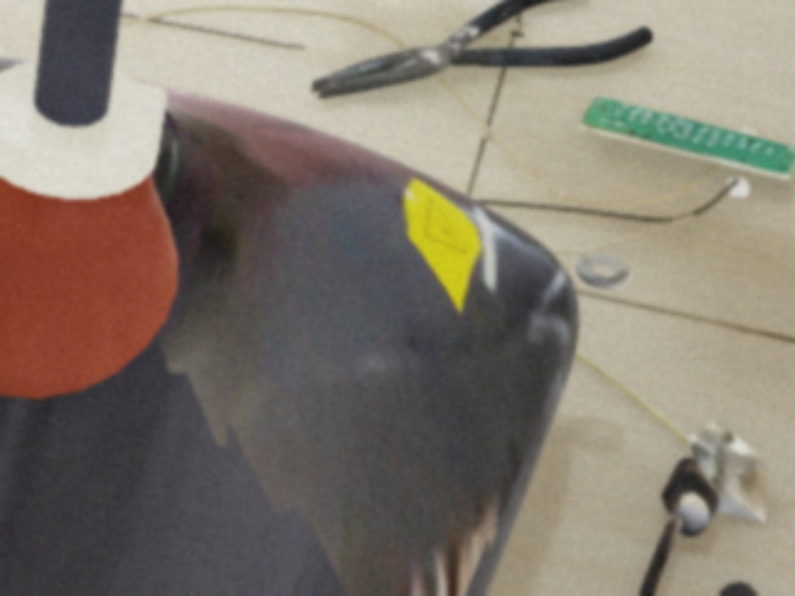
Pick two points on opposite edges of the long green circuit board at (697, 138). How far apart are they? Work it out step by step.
True size ≈ 9.5 cm
Edge pixels: (586, 111), (794, 163)
Size in the image = √((794 - 586)² + (163 - 111)²) = 214 px
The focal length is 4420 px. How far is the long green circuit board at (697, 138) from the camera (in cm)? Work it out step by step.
Depth = focal length × true size / size in the image = 4420 × 9.5 / 214 = 196.2 cm
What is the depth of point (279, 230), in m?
1.67
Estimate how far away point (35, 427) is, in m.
1.60
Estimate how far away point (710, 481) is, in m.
1.76
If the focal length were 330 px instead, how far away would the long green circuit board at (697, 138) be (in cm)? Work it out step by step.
Depth = focal length × true size / size in the image = 330 × 9.5 / 214 = 14.6 cm
